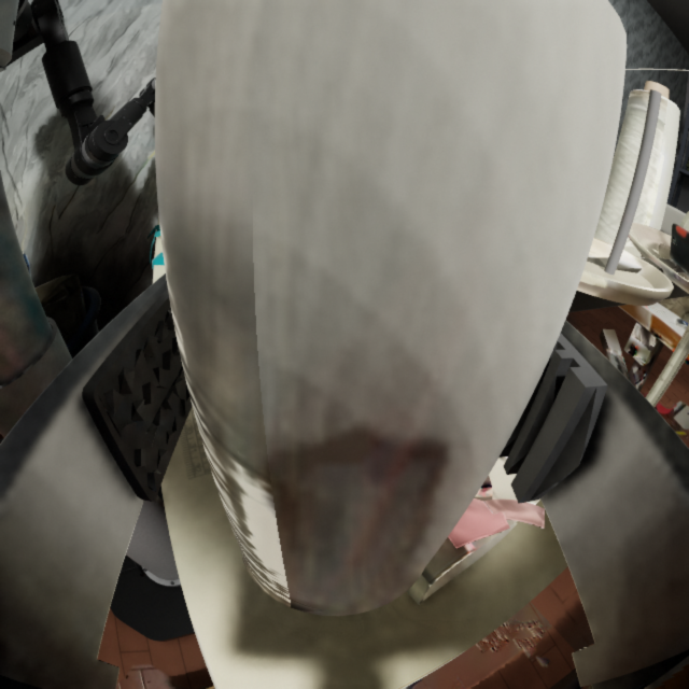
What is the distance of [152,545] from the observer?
2.057 ft

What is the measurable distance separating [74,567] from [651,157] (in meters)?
0.404

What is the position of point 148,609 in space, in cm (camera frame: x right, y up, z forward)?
(-55.7, -75.2, 67.9)

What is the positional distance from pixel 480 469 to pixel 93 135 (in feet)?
2.346

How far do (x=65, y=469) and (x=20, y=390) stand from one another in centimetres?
48.4

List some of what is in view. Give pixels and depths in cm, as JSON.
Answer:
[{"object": "thread stand", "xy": [606, 269], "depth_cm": 13.6}]

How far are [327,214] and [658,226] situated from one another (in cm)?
38.8

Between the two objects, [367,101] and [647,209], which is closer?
[367,101]

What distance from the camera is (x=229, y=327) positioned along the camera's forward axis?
3.1cm

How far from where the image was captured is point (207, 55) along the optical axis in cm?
1.8

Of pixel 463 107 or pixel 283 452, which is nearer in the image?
pixel 463 107

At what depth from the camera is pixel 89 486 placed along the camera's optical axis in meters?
0.032

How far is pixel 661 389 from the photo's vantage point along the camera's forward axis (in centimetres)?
27.1

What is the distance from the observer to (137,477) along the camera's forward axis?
0.041m

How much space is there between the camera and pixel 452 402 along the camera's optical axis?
1.30 inches

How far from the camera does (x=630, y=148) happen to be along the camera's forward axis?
210mm

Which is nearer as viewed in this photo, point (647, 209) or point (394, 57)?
point (394, 57)

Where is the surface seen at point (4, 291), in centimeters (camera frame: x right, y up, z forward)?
(-40.5, 6.4, 27.4)
